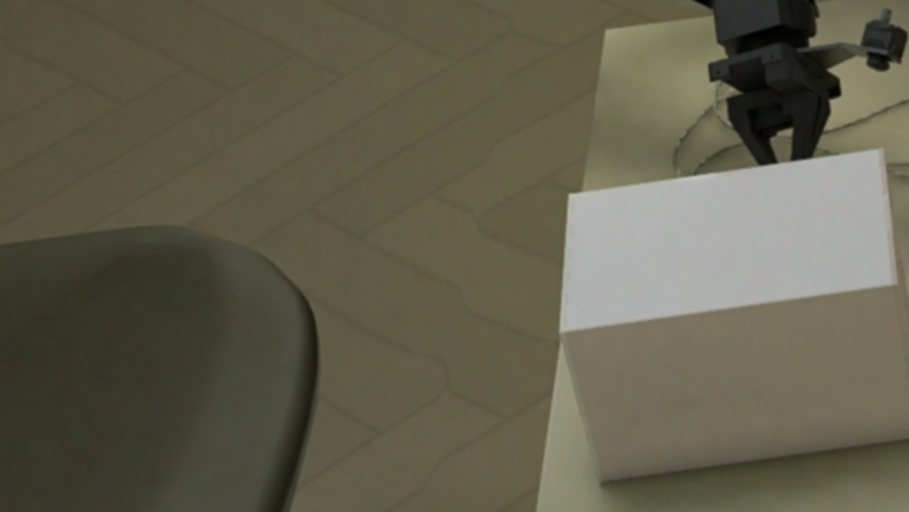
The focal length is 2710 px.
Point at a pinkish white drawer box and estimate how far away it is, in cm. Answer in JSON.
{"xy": [717, 354], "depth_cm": 180.7}
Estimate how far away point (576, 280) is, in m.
1.839
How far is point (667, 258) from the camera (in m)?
1.843
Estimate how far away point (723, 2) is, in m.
2.016
